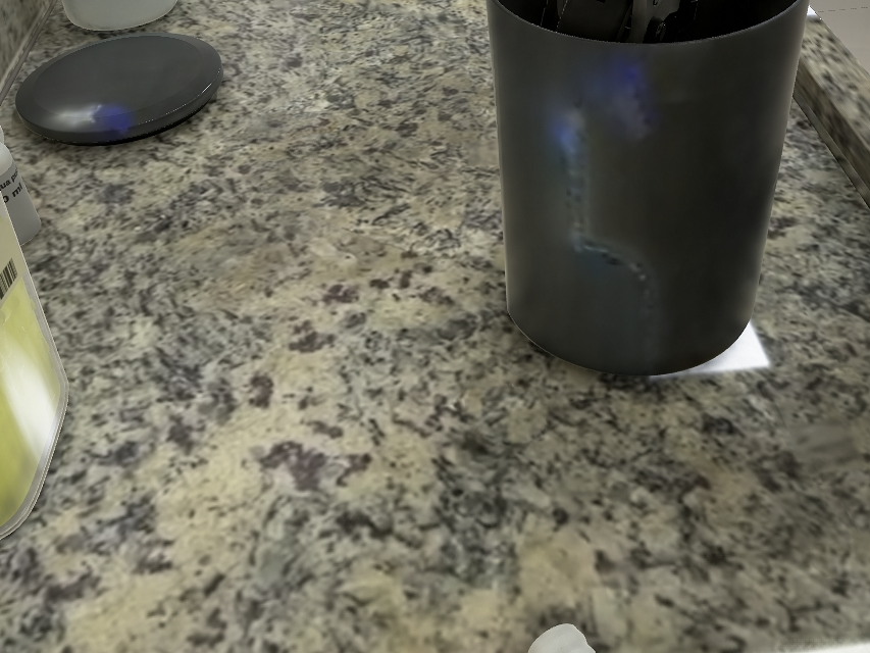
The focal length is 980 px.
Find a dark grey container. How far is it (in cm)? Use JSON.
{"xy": [656, 172], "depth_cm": 37.8}
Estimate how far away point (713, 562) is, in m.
0.37
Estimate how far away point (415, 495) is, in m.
0.40
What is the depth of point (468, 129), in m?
0.62
